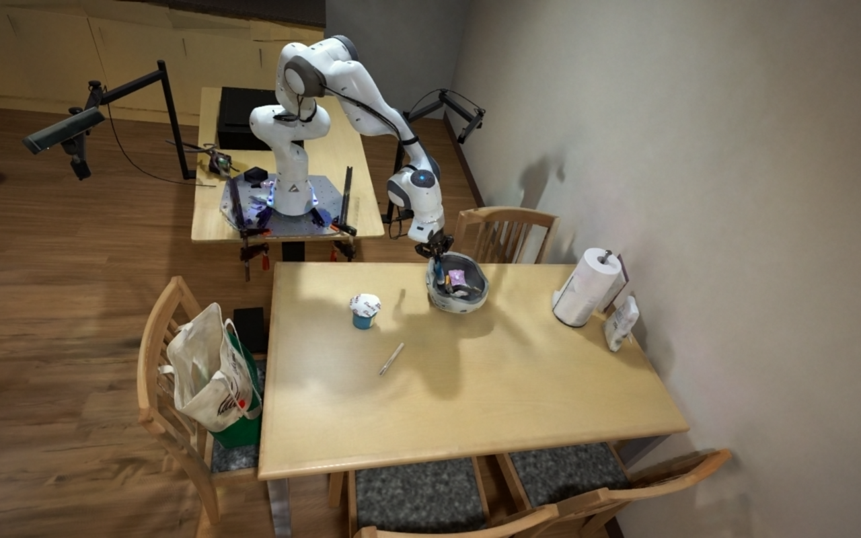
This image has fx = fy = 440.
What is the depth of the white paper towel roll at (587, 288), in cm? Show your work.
True size ≈ 13.1 cm
Opposite edges: (570, 276), (602, 298)
Apparent size = √((602 - 570)² + (298 - 276)²) = 39 px
Distance = focal length × true size / apparent size = 440 × 13.1 / 39 = 147.8 cm
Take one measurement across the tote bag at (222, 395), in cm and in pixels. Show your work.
True size ≈ 44.2 cm
Opposite edges: (180, 326), (252, 444)
Apparent size = √((252 - 180)² + (444 - 326)²) = 138 px
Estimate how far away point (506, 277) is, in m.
1.768
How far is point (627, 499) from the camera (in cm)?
111.7
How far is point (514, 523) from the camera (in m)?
1.011
